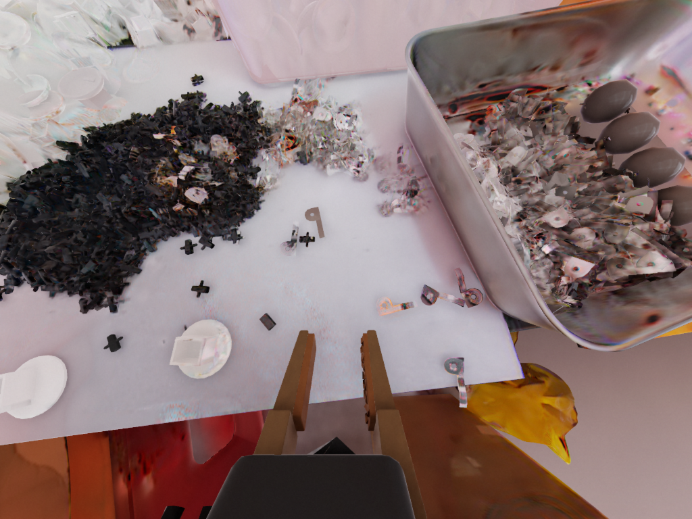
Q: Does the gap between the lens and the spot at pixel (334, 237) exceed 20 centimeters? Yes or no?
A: No.
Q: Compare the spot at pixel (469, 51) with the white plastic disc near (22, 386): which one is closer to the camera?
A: The white plastic disc near (22, 386).
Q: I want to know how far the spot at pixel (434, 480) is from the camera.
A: Approx. 40.2 centimeters.
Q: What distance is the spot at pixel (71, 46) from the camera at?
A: Approx. 17.3 centimeters.
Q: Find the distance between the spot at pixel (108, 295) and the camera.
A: Approx. 13.3 centimeters.
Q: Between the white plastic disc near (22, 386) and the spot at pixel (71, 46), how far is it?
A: Approx. 26.4 centimeters.
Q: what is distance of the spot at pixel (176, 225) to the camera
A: Approx. 13.8 centimeters.
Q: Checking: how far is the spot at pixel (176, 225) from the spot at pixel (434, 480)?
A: Approx. 60.5 centimeters.
